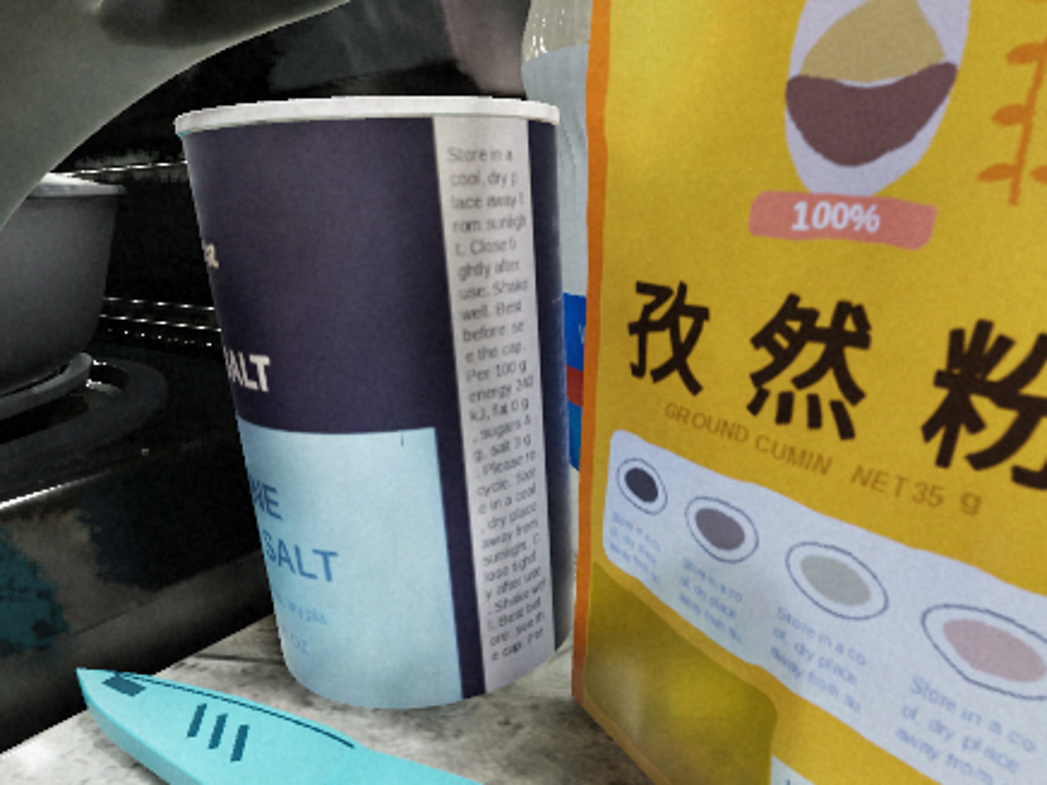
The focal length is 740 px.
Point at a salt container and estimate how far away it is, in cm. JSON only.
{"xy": [455, 548], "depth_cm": 17.1}
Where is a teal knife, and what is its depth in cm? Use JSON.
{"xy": [262, 776], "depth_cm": 15.1}
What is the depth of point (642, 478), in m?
0.144
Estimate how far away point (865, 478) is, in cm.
10.5
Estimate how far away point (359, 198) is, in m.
0.143
